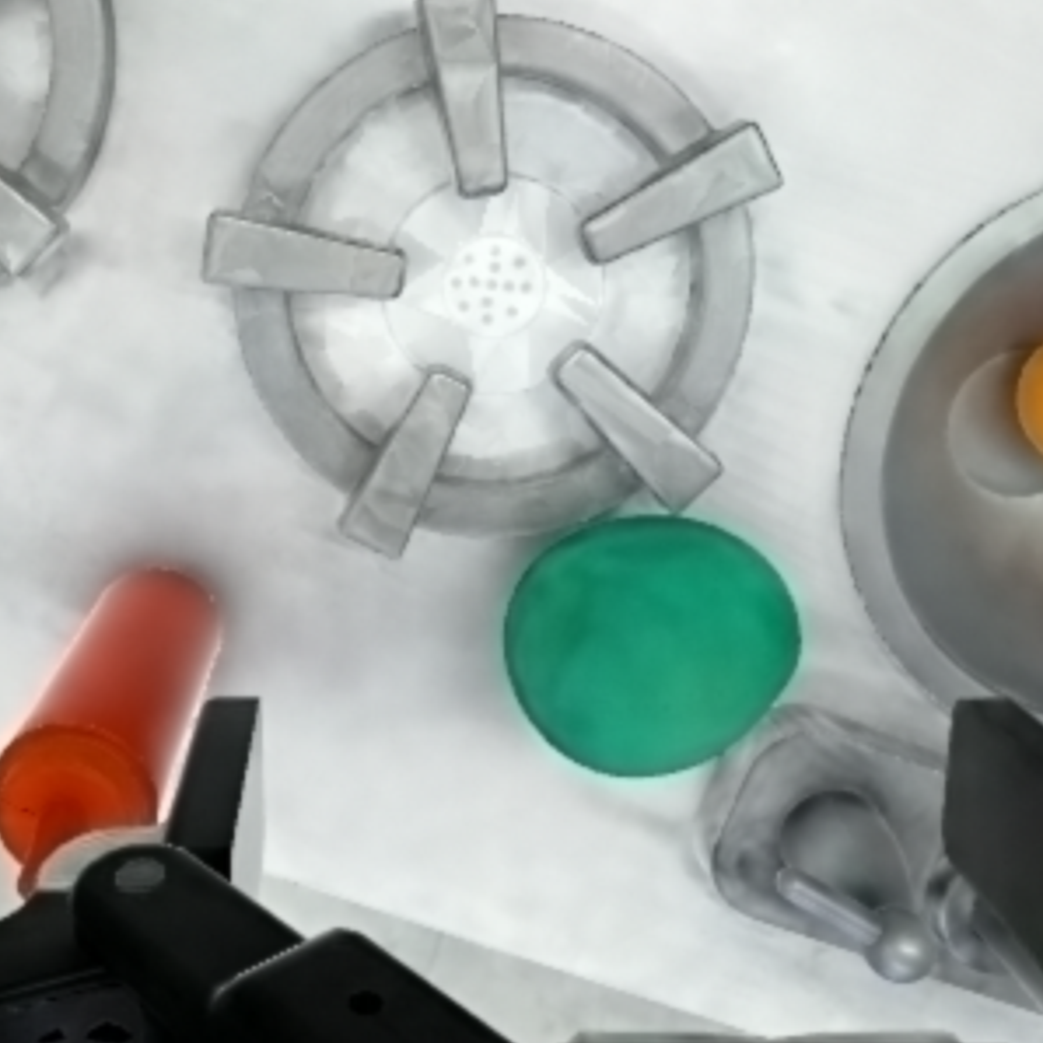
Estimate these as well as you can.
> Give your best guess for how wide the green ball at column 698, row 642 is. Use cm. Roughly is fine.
7
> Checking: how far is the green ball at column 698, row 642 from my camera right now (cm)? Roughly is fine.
27
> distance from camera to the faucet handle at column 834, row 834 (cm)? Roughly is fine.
31
